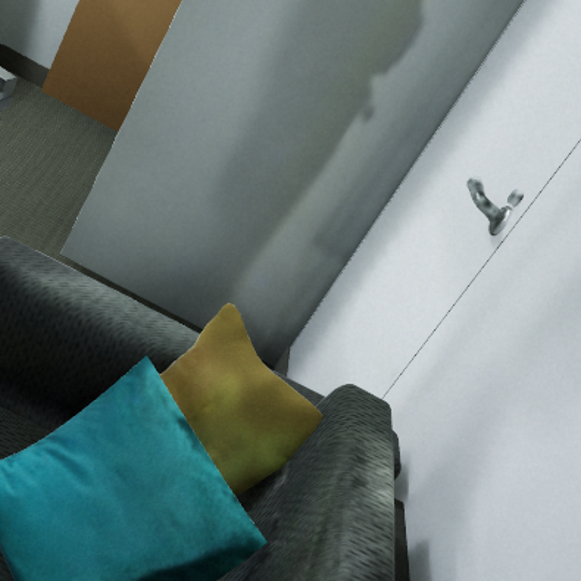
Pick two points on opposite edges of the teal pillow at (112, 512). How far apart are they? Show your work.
True size ~ 29.9 cm
Edge pixels: (13, 577), (207, 451)
Apparent size = sqrt((207 - 13)**2 + (577 - 451)**2) = 231 px
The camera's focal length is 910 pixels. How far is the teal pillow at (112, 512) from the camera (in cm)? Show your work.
Distance from the camera = focal length * true size / apparent size = 910 * 29.9 / 231 = 117.8 cm
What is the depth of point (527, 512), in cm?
112.0
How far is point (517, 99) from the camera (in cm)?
195.3
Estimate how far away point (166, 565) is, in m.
1.150
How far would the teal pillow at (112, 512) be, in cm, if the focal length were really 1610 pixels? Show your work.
Distance from the camera = focal length * true size / apparent size = 1610 * 29.9 / 231 = 208.4 cm
